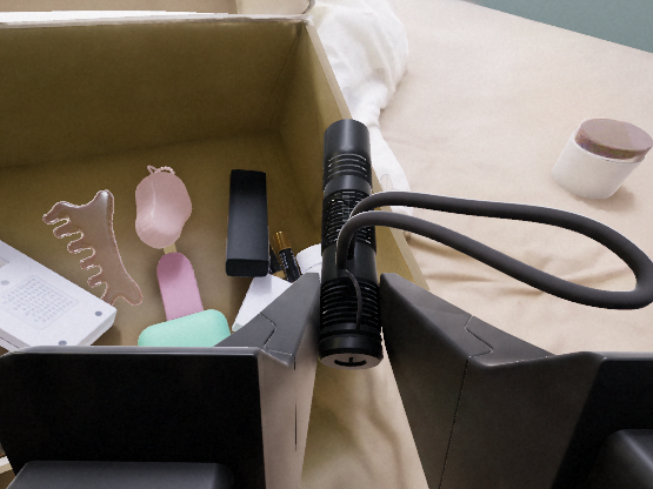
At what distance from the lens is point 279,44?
9.22 inches

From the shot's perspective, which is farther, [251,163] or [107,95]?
[251,163]

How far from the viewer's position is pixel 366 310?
0.10 metres

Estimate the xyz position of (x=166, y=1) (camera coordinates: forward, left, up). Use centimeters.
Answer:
(32.8, 14.2, 21.5)

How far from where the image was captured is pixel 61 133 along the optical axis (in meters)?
0.23

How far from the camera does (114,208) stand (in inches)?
9.81

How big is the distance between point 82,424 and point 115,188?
0.26 m

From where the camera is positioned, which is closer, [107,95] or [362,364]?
[362,364]

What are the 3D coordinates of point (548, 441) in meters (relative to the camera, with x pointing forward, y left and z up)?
(0.043, -0.025, -0.023)

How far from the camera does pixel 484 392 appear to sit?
0.181 ft

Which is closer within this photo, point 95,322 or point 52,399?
point 52,399

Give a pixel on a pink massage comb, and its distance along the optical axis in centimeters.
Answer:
(93,223), 23.3 centimeters

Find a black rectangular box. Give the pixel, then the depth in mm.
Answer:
(250,259), 220 mm

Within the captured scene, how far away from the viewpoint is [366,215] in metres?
0.08

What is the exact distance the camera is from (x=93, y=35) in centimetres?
18.5

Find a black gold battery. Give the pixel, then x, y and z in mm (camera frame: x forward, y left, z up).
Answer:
[291,278], at (260, 25, -24)

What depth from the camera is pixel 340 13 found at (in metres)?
0.46

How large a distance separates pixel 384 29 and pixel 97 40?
1.273ft

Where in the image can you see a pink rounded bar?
[185, 303]

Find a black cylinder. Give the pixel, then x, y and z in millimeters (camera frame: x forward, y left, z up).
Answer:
(351, 203), at (120, -8, 13)

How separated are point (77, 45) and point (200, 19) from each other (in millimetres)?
64

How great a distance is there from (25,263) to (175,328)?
0.311 feet
